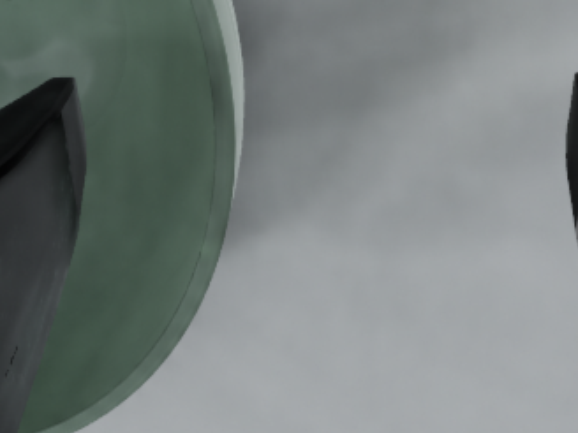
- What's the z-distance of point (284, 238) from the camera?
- ~21.8 centimetres
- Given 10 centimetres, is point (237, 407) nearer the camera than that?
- No
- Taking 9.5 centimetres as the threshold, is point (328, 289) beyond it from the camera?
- Yes
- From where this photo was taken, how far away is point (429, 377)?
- ~22.1 centimetres
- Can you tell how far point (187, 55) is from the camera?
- ~19.6 centimetres
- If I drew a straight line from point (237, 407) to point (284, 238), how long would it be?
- ~4.5 centimetres
